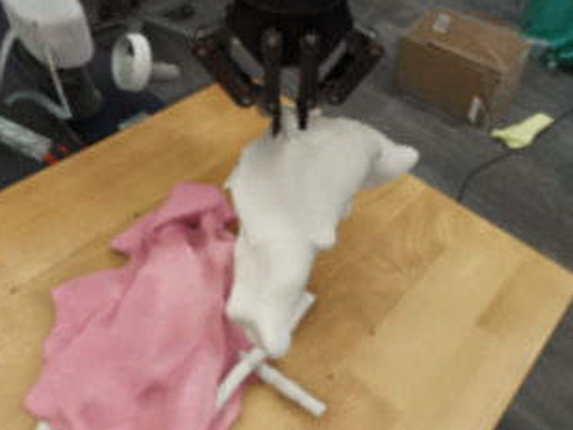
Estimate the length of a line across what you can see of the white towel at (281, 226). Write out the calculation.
Actual size ≈ 17.4 cm
Edge pixels: (226, 308), (353, 120)
Apparent size = √((353 - 226)² + (308 - 120)²) = 227 px
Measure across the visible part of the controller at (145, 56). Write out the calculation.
Actual size ≈ 7.0 cm
Edge pixels: (145, 38), (145, 85)
Apparent size = 85 - 38 = 47 px
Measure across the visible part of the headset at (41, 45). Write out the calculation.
Actual size ≈ 12.6 cm
Edge pixels: (1, 46), (92, 44)
Apparent size = √((92 - 1)² + (46 - 44)²) = 91 px
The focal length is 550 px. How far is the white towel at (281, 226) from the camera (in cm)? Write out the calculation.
Distance from the camera = focal length · actual size / apparent size = 550 · 17.4 / 227 = 42.2 cm
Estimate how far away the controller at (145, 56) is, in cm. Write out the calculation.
Distance from the camera = focal length · actual size / apparent size = 550 · 7.0 / 47 = 81.9 cm
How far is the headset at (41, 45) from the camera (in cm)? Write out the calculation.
Distance from the camera = focal length · actual size / apparent size = 550 · 12.6 / 91 = 76.2 cm
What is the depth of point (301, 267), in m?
0.403
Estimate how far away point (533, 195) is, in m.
2.043
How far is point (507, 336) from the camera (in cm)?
58.6
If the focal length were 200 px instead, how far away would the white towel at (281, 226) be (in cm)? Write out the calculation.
Distance from the camera = focal length · actual size / apparent size = 200 · 17.4 / 227 = 15.3 cm
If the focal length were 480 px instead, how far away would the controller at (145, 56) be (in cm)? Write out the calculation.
Distance from the camera = focal length · actual size / apparent size = 480 · 7.0 / 47 = 71.5 cm
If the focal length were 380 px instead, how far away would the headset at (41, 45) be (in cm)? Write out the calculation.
Distance from the camera = focal length · actual size / apparent size = 380 · 12.6 / 91 = 52.6 cm
